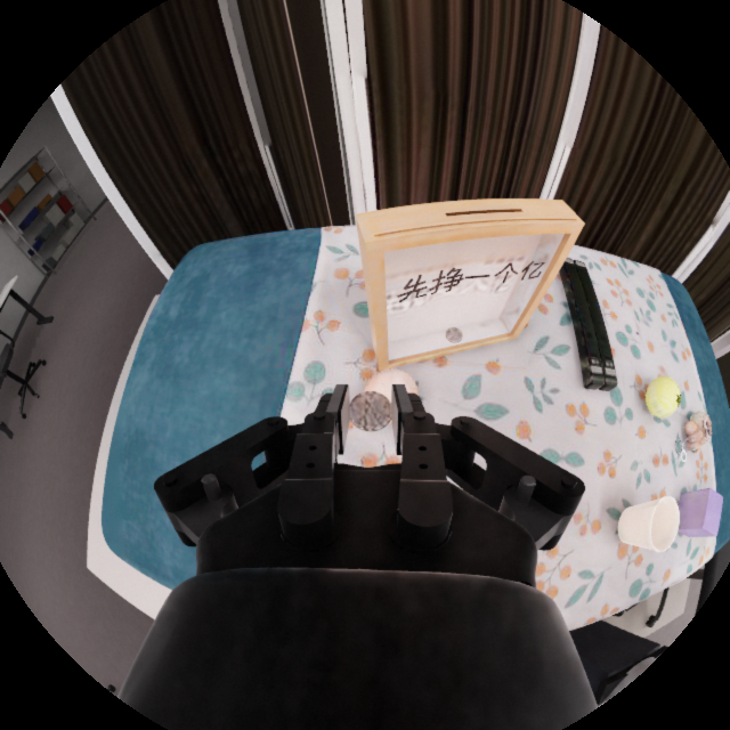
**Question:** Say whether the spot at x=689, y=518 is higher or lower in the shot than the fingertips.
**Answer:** lower

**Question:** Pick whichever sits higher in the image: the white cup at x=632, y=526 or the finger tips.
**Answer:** the finger tips

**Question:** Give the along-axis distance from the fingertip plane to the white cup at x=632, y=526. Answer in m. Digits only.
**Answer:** 0.016

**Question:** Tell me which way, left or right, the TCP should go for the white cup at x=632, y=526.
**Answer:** right

